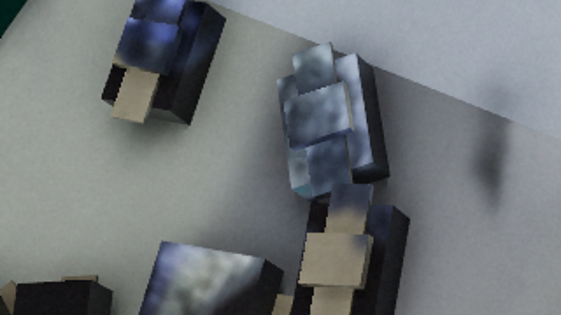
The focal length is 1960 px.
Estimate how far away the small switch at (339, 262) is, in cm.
40.4
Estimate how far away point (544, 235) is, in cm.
39.5
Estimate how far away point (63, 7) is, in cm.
46.1
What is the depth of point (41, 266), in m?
0.441
